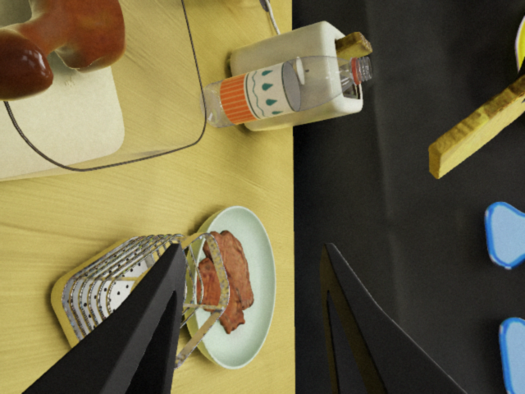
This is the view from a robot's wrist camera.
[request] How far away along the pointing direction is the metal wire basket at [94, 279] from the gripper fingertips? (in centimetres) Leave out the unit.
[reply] 7.3
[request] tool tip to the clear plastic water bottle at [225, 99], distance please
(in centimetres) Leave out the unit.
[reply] 37.2
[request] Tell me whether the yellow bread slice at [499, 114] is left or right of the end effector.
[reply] right
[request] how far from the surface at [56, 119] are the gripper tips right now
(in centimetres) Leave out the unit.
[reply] 22.8
